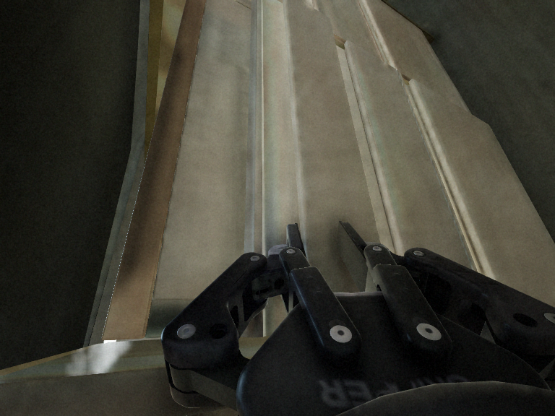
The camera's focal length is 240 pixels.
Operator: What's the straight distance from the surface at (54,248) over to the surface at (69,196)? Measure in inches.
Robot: 4.2
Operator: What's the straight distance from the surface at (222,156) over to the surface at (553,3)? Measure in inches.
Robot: 32.7
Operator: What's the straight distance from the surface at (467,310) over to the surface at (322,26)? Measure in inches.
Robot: 13.9
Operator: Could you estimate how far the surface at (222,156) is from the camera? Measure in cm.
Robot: 19.7
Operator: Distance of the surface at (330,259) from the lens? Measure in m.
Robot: 0.166
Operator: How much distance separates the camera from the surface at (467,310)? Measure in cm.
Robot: 10.7
